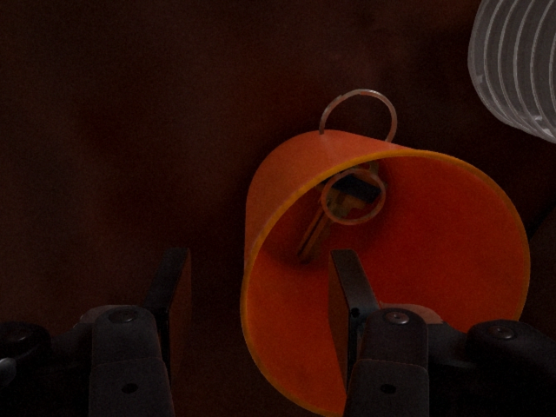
Checking the keys near x=360, y=185 against the point at x=174, y=393, the farther from the camera turns out to be the point at x=174, y=393.
Of the point at x=273, y=203 and the point at x=168, y=67, nearest the camera position is the point at x=273, y=203.
The point at x=19, y=409 is at a depth of 0.114 m.
The point at x=168, y=67 and the point at x=273, y=203 are 0.081 m apart.
The camera is separated from the point at x=373, y=167 by 0.219 m.
The depth of the point at x=407, y=213 is 0.232 m.
The point at x=102, y=57 appears at a camera distance of 0.216 m.
A straight line from the keys near x=360, y=185 to the point at x=102, y=57 would be 0.099 m long.
